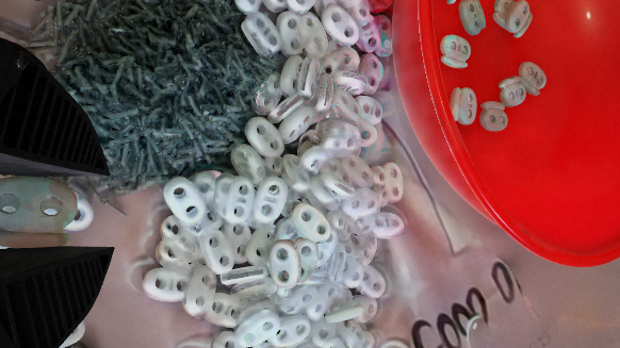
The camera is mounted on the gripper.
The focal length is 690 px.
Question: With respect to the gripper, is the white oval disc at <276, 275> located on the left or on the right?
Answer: Right.

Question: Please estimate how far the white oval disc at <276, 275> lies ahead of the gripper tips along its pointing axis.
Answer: 5.7 in.

